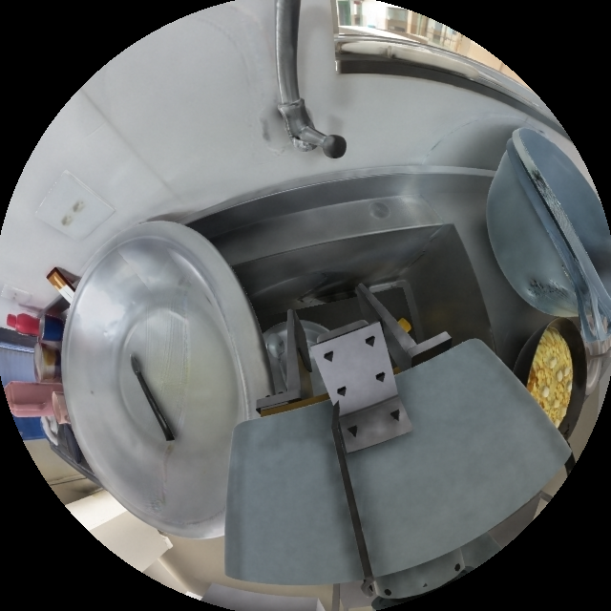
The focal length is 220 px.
The difference in camera distance, the thin rectangular slab @ (x=63, y=288) minus the metal tap @ (x=334, y=146), is 125 mm.
From the viewpoint of this photo, the black frying pan @ (x=523, y=361) is 208 mm away.
From the viewpoint of this photo, pixel (x=532, y=265) is 171 mm away.
The 3D distance between pixel (x=145, y=375) and the black utensil @ (x=164, y=425) comes to 105 mm.
The Euclidean distance from the large metal basin @ (x=194, y=318) to the black frying pan @ (x=523, y=361) measures 553 mm.
Between the large metal basin @ (x=194, y=318) and the blue bowl @ (x=537, y=267), the one closer to the camera is the blue bowl.
